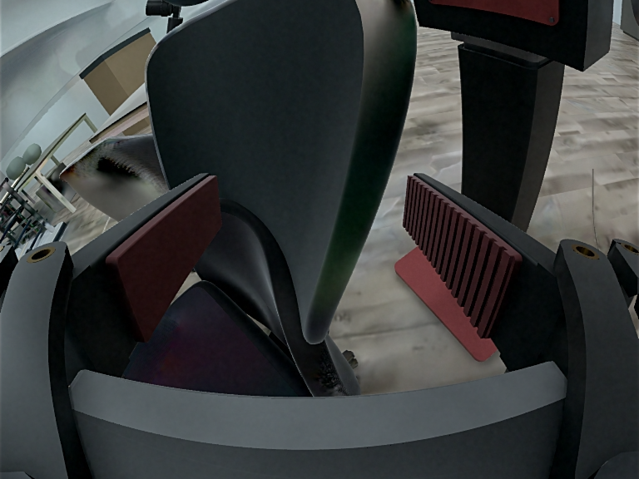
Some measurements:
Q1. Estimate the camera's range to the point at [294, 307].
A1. roughly 33.4 cm

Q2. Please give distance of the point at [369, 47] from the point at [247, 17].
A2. roughly 19.5 cm

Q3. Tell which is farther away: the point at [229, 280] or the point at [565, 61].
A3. the point at [229, 280]

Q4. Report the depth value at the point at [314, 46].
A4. roughly 16.8 cm

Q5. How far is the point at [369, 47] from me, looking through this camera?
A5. roughly 10.9 cm

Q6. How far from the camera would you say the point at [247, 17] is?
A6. roughly 22.3 cm

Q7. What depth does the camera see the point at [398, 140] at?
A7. roughly 13.7 cm

